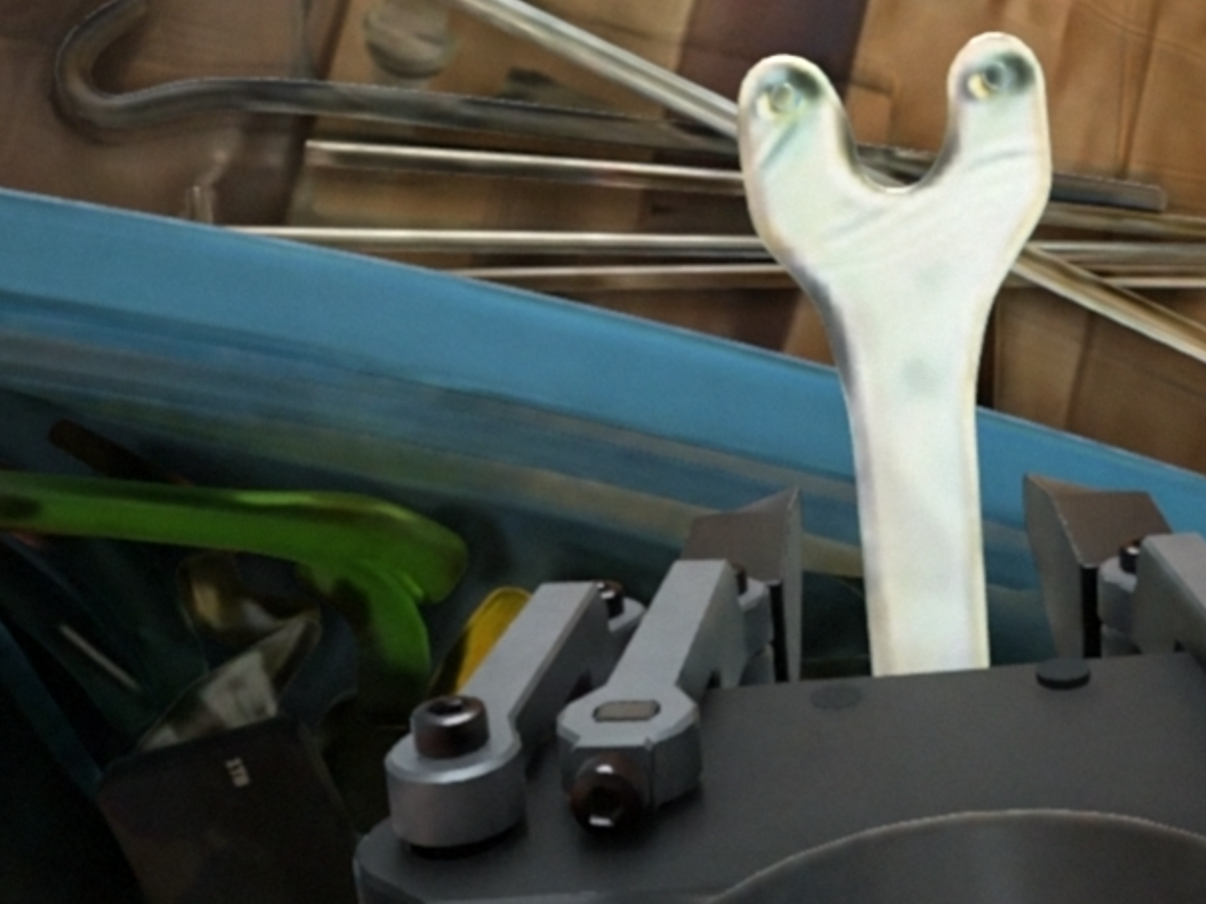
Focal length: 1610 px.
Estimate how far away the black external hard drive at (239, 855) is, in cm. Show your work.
Actual span ≈ 8.4 cm
Endpoints: (140, 883), (353, 824)
Span in pixels = sqrt((353 - 140)^2 + (883 - 824)^2) = 221 px
Depth = focal length * actual span / span in pixels = 1610 * 8.4 / 221 = 61.2 cm
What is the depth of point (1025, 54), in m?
0.243
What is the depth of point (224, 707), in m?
0.650
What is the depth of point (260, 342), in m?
0.305
